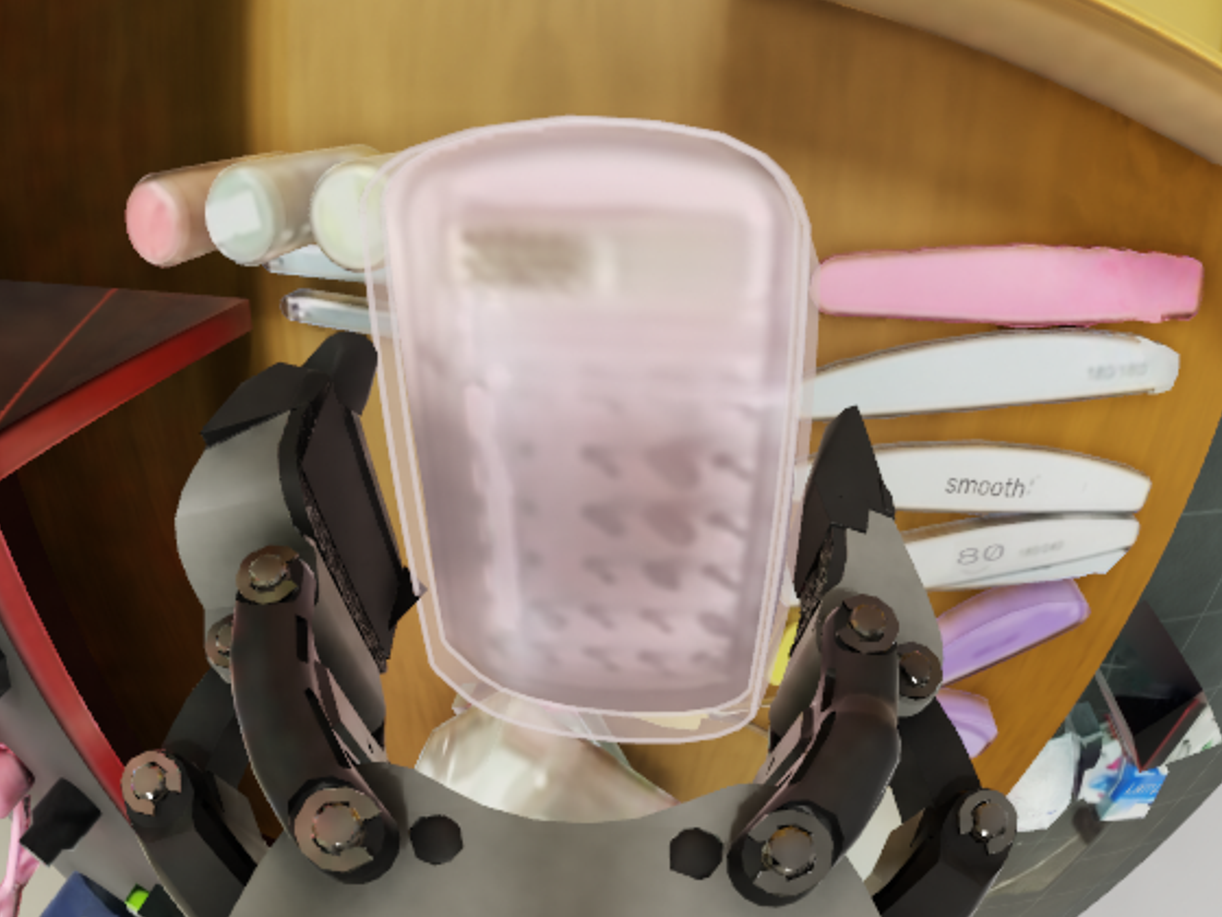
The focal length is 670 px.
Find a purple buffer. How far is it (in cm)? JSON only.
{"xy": [978, 632], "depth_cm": 24.9}
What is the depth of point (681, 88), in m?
0.219
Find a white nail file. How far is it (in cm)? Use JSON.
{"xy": [950, 487], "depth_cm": 24.4}
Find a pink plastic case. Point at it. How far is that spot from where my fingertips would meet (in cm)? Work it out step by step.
Where the fingertips would meet: pixel (602, 418), depth ≈ 13.0 cm
Pink plastic case: pixel (616, 298), depth ≈ 9.5 cm
Forward = object depth - fingertip depth = 9.5 - 13.0 = -3.5 cm
Right of the fingertips ≈ 0.0 cm
Down from the fingertips ≈ -2.0 cm
Straight-line distance = √(forward² + right² + down²) = √((-3.5)² + 0.0² + (-2.0)²) = 4.0 cm
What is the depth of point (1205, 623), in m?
1.060
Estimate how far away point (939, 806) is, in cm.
6.3
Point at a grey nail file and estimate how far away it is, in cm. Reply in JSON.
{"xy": [974, 372], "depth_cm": 22.6}
